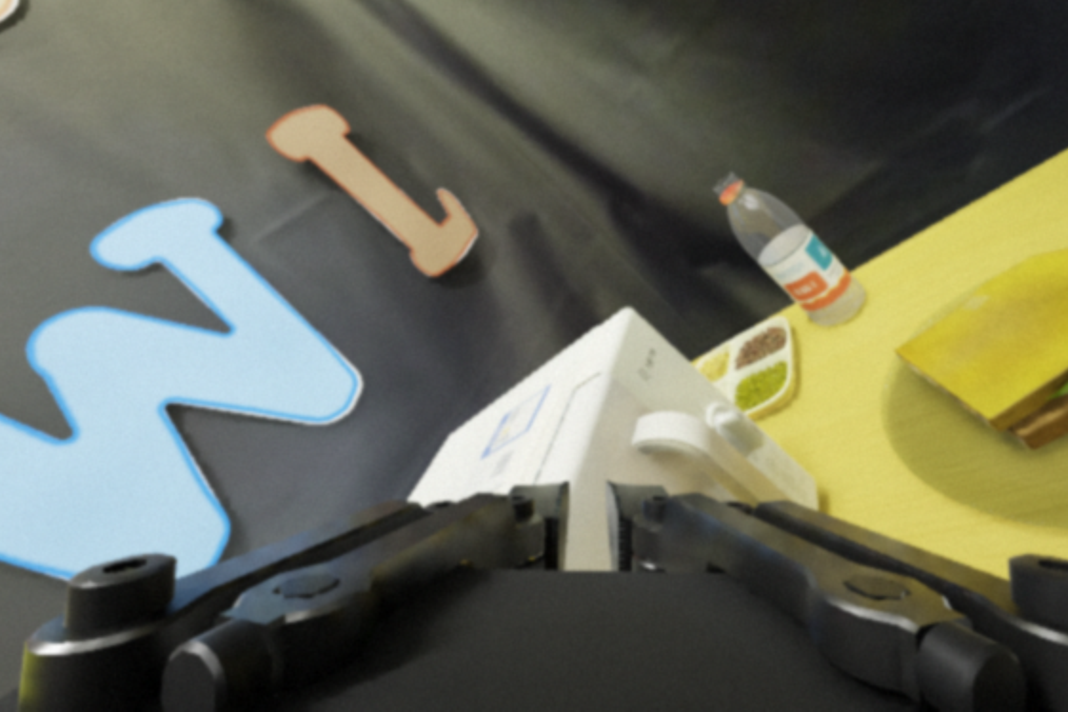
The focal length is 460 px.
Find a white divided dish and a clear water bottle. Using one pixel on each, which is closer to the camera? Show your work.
White divided dish: at (726, 385), depth ≈ 61.4 cm
Clear water bottle: at (802, 263), depth ≈ 51.3 cm
Compare the depths: 51.3 < 61.4
Answer: clear water bottle
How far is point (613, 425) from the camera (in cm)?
26.6
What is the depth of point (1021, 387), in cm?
30.0
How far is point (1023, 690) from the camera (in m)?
0.033
